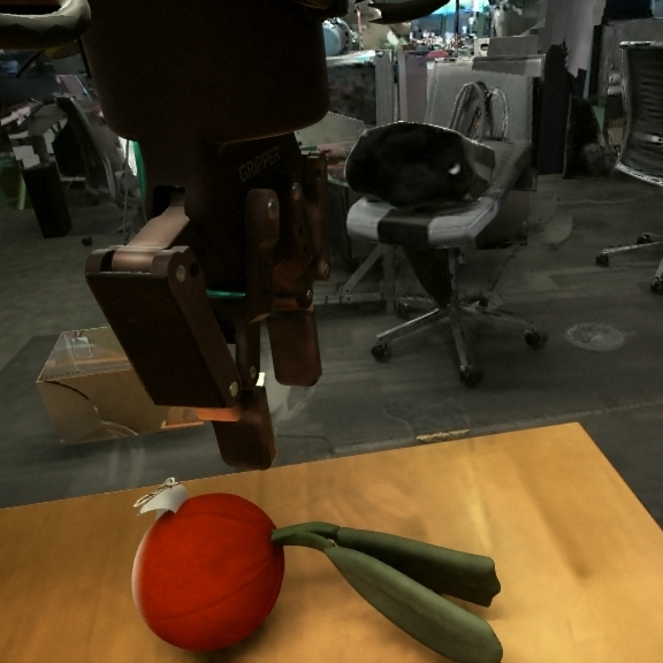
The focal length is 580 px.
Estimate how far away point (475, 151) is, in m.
1.757
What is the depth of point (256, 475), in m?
0.431
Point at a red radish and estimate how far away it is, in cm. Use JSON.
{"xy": [191, 570], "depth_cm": 27.5}
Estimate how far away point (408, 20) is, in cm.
16.5
